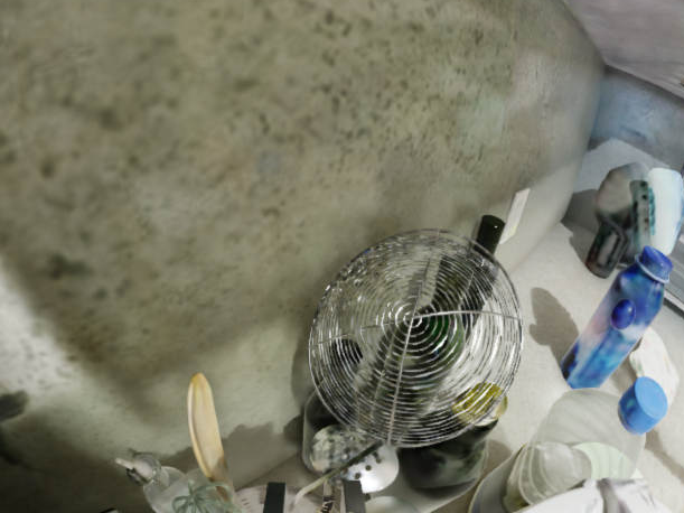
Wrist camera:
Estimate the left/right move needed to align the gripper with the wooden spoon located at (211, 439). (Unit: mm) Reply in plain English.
68 mm to the left.
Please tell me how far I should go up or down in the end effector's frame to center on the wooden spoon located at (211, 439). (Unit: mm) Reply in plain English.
Move the gripper 31 mm down.
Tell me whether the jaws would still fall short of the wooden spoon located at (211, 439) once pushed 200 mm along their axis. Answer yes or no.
No.
